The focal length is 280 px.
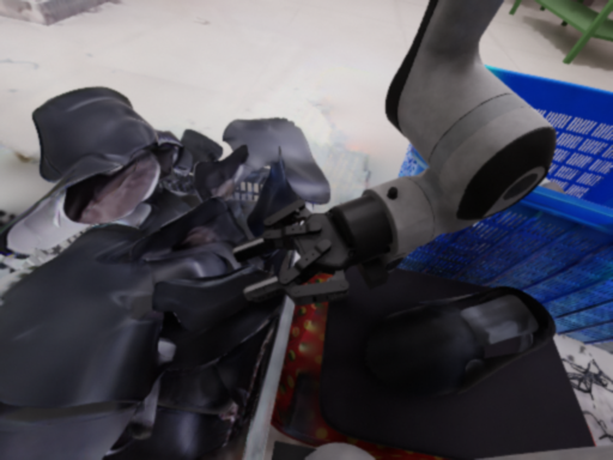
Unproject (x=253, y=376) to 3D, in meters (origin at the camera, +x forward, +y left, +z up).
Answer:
(0.392, 0.074, -0.205)

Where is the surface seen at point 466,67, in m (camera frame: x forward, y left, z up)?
(0.264, -0.150, 0.153)

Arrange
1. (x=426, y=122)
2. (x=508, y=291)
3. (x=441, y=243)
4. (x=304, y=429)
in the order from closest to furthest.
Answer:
(x=426, y=122), (x=304, y=429), (x=508, y=291), (x=441, y=243)

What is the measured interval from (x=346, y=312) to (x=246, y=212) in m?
0.272

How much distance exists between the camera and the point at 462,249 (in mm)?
574

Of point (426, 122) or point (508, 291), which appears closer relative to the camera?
point (426, 122)

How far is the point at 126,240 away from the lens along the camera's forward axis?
1.196ft

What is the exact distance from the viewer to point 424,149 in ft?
0.956

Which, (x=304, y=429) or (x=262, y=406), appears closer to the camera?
(x=262, y=406)

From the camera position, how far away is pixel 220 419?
39.8 cm

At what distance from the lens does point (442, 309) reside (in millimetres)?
398

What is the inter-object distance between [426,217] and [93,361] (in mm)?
357

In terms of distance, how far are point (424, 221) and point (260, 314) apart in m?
0.243

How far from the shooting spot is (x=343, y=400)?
0.357m

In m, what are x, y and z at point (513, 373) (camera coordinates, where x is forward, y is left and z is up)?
(0.407, -0.299, -0.207)

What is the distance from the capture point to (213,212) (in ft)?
1.233

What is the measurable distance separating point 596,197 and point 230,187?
107.2 centimetres

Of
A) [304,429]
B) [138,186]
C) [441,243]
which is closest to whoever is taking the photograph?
[304,429]

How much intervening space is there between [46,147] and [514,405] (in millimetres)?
741

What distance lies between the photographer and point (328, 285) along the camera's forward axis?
28.5 cm

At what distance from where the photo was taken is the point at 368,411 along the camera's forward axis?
1.157 ft

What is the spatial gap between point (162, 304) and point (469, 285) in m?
0.482
